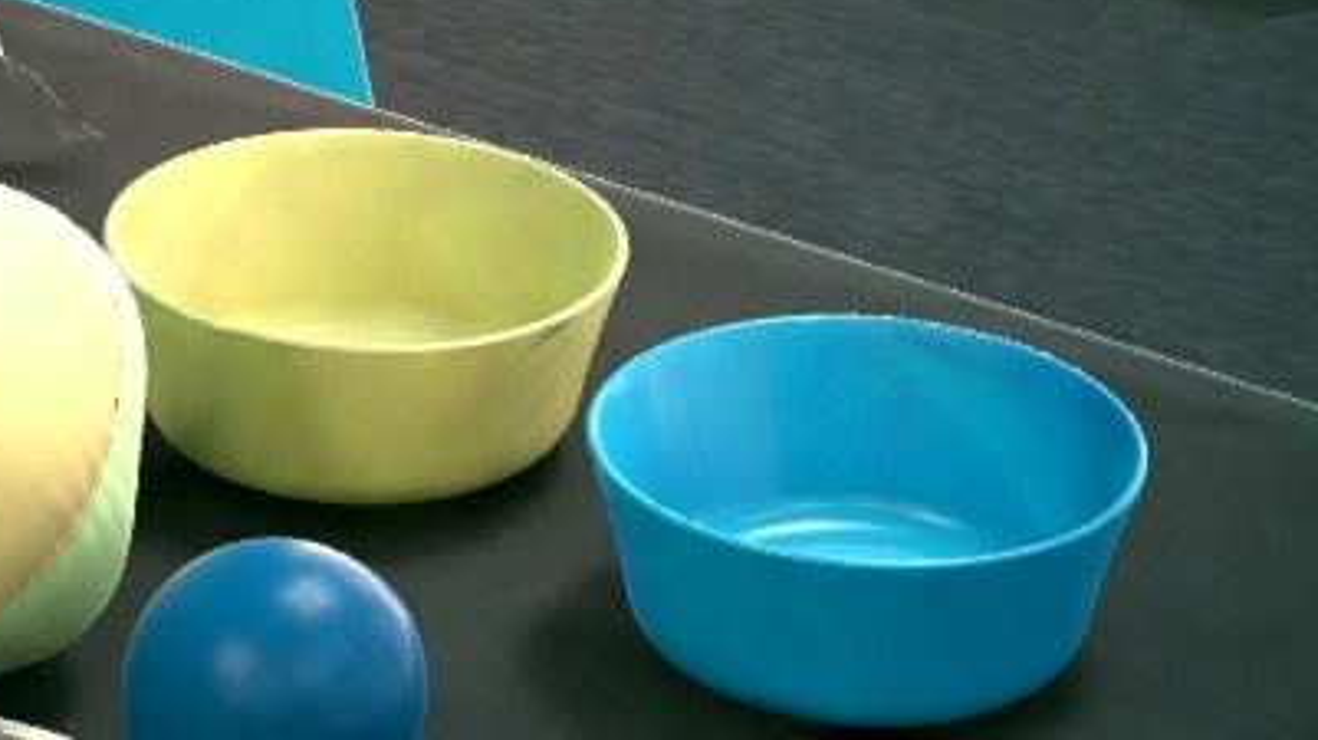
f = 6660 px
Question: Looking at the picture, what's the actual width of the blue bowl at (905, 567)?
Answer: approx. 0.11 meters

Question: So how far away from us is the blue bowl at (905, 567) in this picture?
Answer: approx. 1.34 meters

